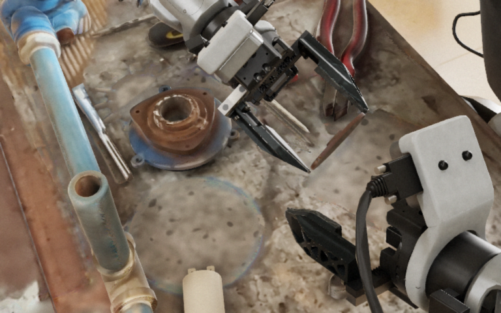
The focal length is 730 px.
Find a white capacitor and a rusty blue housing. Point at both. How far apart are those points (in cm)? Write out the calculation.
White capacitor: at (199, 289), depth ~ 59.1 cm
Rusty blue housing: at (176, 140), depth ~ 69.1 cm
Difference in the image plane ~ 12.6 cm
Depth difference = 69.1 - 59.1 = 10.0 cm
Straight-line distance = sqrt(difference in the image plane**2 + depth difference**2) = sqrt(12.6**2 + 10.0**2) = 16.1 cm
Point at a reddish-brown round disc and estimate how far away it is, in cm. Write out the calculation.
Position in the image: (348, 130)
Opposite edges: (310, 166), (363, 113)
Apparent span = sqrt((363 - 310)**2 + (166 - 113)**2) = 75 px
Real span ~ 5.8 cm
Depth = focal length * real span / apparent span = 730 * 5.8 / 75 = 56.5 cm
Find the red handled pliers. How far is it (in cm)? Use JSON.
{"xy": [355, 49], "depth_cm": 77.4}
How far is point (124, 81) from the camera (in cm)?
78.7
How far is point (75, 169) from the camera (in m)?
0.664
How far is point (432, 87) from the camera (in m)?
0.760
